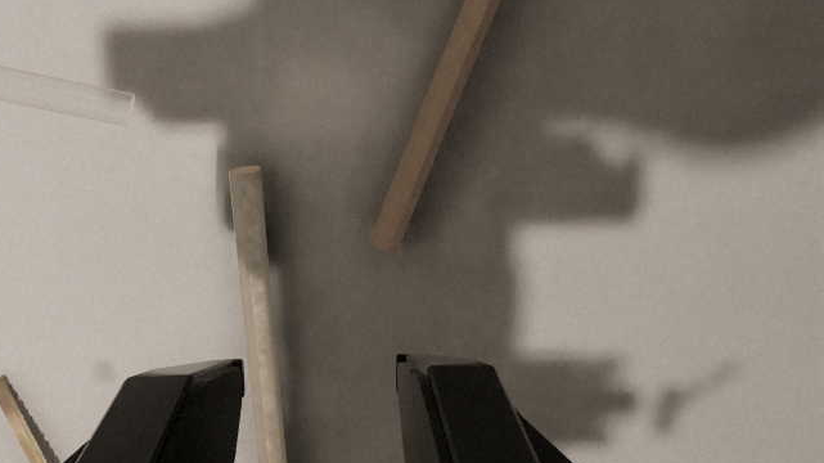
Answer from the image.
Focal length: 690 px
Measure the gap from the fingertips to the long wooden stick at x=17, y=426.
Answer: Approximately 3.4 inches.
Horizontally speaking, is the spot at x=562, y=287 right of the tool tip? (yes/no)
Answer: Yes
